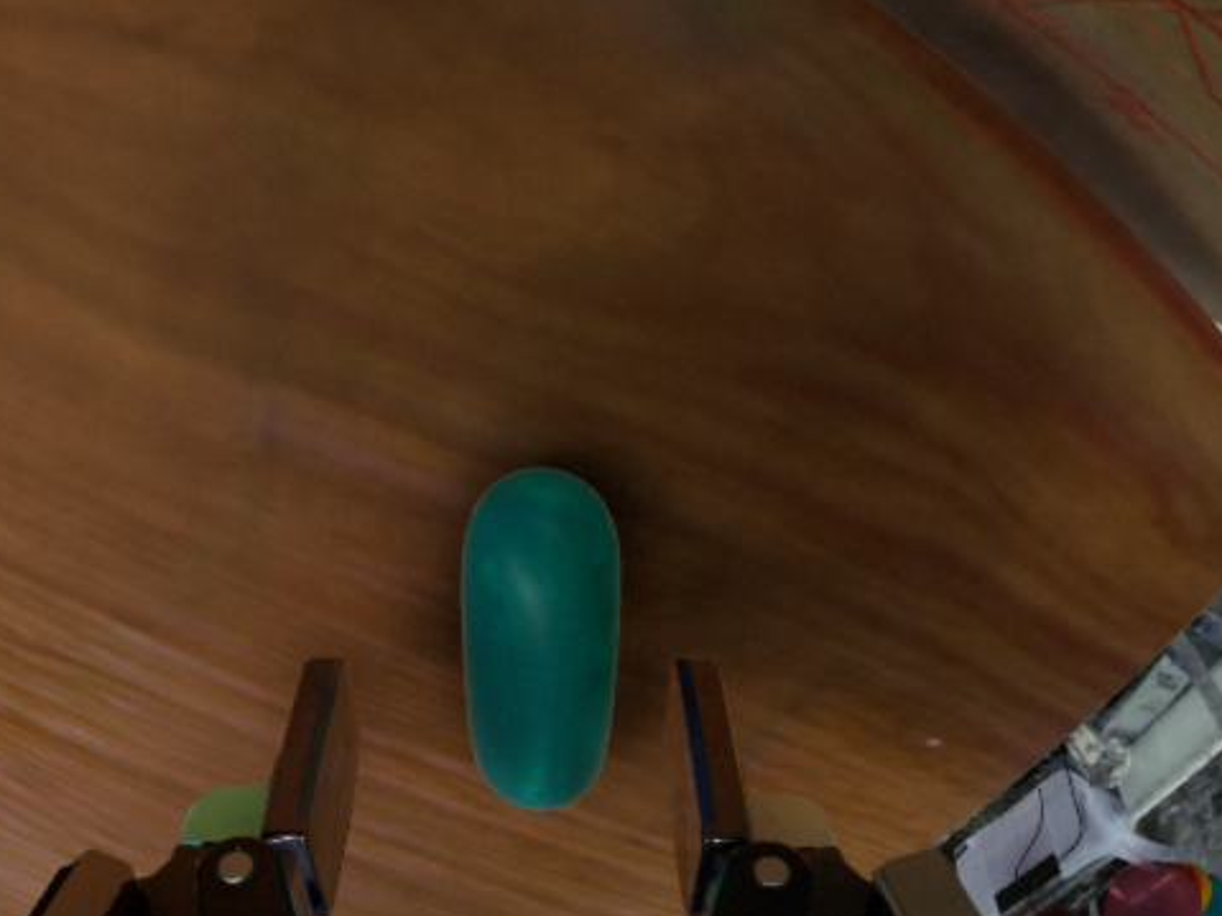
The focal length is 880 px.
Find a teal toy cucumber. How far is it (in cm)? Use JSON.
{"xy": [547, 567], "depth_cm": 12.6}
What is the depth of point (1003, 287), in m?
0.115
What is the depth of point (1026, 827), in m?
1.121
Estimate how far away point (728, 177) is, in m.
0.109
